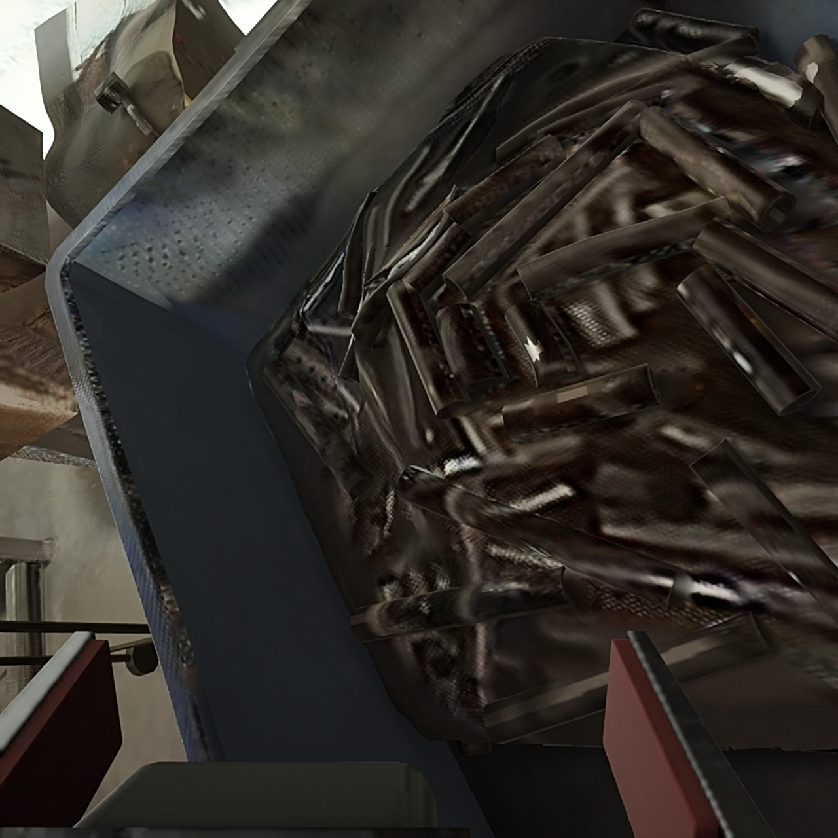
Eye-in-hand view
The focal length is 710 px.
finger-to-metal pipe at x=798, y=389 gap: 16.6 cm
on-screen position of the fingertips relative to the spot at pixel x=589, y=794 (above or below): above
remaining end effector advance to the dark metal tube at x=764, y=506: 9.7 cm
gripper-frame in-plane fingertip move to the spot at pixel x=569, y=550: 6.4 cm to the right, 3.0 cm down
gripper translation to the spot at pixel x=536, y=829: 6.0 cm to the right, 16.3 cm down, 12.5 cm forward
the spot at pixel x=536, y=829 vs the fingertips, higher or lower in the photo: lower
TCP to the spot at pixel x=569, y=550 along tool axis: 11.7 cm
